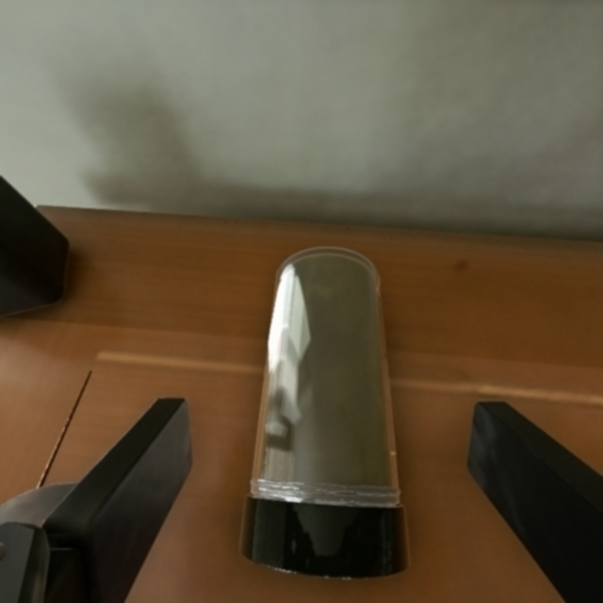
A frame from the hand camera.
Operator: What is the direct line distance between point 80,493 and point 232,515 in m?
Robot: 0.071 m.
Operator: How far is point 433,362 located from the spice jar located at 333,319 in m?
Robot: 0.064 m.
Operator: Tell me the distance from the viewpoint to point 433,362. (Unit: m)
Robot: 0.130 m.
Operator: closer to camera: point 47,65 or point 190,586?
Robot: Point 190,586.
